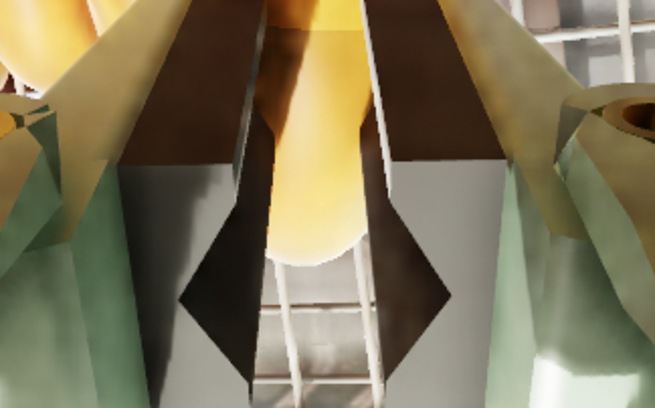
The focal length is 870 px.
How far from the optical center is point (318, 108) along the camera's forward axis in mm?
101

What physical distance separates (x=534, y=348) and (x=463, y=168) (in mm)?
13

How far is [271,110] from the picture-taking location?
0.101 metres

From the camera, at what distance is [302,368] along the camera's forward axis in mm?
344

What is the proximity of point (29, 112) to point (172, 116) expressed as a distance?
0.049 feet

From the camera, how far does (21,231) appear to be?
0.138 ft

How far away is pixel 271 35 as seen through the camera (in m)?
0.095

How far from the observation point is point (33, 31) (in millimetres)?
214

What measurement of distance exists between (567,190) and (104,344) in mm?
29

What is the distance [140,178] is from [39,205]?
1.2 cm

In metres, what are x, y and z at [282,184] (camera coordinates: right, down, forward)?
(-0.006, -0.002, 0.110)

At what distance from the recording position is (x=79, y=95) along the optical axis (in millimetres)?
64

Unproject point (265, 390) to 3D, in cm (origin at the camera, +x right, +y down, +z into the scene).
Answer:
(-2.4, 7.2, 33.8)

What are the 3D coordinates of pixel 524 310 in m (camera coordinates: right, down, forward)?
(0.012, 0.006, 0.052)

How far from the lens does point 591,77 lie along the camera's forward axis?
0.302 meters

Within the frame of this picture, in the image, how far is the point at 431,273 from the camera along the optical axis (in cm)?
6.6

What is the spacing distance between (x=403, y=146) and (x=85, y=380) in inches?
0.98
